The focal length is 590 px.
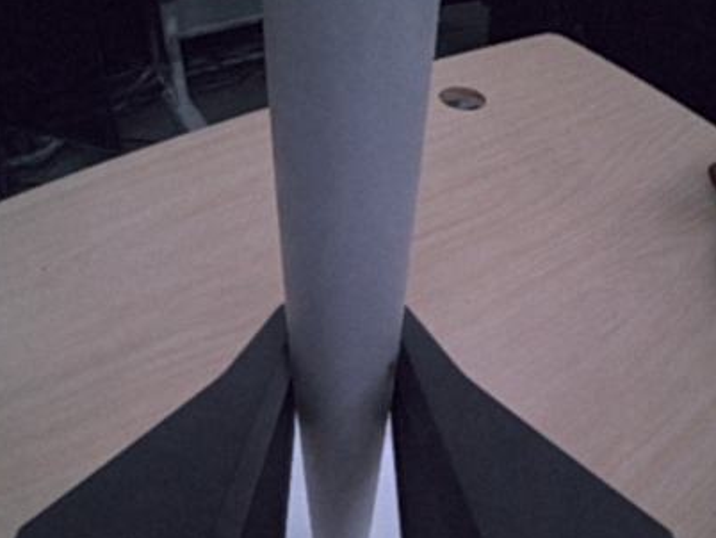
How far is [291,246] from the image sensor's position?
7.6 centimetres

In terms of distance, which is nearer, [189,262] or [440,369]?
[440,369]

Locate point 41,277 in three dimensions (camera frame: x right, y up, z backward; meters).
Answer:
(-0.239, -0.009, -0.402)

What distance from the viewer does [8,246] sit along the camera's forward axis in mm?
423

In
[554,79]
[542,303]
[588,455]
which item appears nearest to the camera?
[588,455]

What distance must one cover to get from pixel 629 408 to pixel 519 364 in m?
0.08

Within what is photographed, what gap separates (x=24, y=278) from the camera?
0.40 metres

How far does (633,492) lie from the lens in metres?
0.30

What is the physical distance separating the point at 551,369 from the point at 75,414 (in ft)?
0.98

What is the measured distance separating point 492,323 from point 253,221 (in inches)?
7.73

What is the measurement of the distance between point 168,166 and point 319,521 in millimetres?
416

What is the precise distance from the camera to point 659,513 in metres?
0.29

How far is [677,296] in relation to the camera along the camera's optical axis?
404mm

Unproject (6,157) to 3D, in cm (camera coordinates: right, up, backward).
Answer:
(-107.4, 32.7, -154.9)

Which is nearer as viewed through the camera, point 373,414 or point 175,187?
point 373,414

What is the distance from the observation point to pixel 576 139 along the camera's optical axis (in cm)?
54.5

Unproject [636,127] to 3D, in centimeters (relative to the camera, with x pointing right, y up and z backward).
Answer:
(30.0, 14.8, -57.0)

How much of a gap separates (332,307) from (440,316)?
1.040 ft

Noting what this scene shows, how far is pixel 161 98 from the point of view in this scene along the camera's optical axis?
1.77 metres

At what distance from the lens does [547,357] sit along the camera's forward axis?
1.204 feet

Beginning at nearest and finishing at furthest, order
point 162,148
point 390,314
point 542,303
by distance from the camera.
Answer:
1. point 390,314
2. point 542,303
3. point 162,148

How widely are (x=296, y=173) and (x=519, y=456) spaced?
41mm

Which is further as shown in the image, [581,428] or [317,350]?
[581,428]
